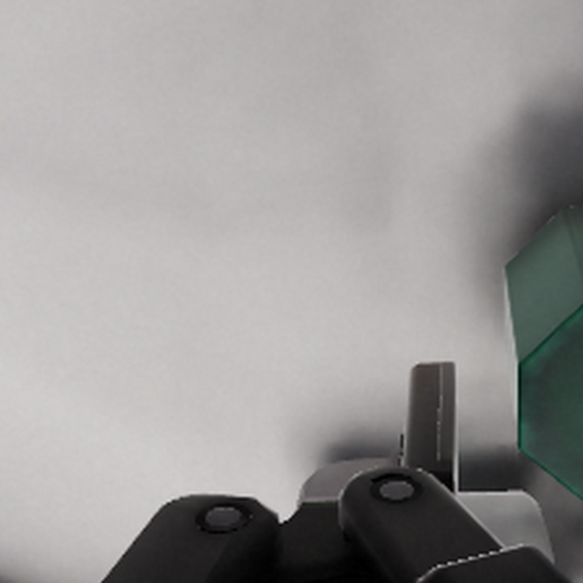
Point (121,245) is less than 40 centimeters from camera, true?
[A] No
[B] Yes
[B] Yes
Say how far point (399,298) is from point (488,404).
3 centimeters.
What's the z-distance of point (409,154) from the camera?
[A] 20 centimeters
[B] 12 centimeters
[A] 20 centimeters
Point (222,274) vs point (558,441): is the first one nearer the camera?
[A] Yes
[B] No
[B] No
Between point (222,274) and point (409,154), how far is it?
4 centimeters.
